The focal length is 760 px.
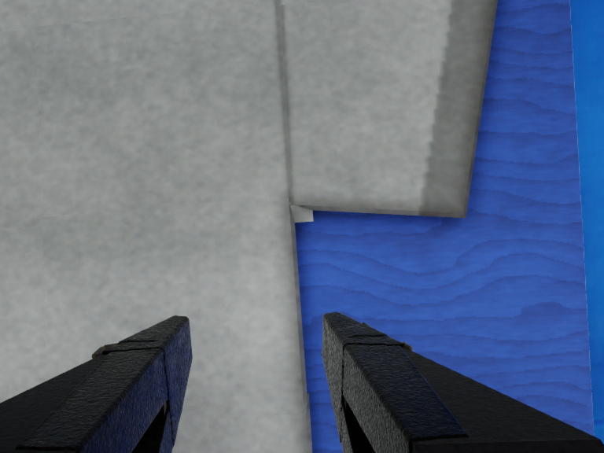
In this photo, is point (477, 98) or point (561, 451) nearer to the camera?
point (561, 451)

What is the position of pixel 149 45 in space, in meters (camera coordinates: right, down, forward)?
(-0.049, -0.058, 0.244)

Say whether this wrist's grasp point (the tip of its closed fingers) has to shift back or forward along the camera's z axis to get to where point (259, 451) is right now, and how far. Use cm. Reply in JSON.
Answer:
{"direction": "forward", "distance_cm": 5.8}

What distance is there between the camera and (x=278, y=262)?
0.233 metres

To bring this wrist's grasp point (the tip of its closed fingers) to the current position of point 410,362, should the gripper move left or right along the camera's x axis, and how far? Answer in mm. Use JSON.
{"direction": "right", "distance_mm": 28}

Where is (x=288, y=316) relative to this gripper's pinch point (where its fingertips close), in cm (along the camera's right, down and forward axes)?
(0.6, 0.6, 6.2)

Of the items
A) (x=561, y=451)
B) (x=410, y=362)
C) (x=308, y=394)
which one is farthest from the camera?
(x=308, y=394)

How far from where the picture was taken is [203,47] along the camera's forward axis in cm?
24.2

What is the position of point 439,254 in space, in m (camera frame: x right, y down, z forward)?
(0.042, 0.009, 0.234)

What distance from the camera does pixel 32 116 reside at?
244 mm

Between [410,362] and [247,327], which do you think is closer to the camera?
[410,362]

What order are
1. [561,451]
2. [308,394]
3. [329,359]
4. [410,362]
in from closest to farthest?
[561,451], [410,362], [329,359], [308,394]

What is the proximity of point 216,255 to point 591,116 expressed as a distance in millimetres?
168

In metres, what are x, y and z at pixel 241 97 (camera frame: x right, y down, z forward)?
(-0.019, -0.041, 0.239)

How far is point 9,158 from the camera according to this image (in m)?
0.243

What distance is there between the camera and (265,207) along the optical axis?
23.5cm

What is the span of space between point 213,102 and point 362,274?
0.072 metres

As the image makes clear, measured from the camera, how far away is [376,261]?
0.772 ft

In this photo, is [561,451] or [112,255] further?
[112,255]

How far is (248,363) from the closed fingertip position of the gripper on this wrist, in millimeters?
65

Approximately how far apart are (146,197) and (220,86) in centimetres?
4.2

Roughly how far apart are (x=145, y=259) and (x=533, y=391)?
0.124m

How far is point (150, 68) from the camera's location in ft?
0.796

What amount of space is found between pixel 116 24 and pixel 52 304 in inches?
3.63

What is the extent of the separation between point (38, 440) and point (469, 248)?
6.42 inches

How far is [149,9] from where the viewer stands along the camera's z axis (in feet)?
0.803

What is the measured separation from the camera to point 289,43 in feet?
0.788
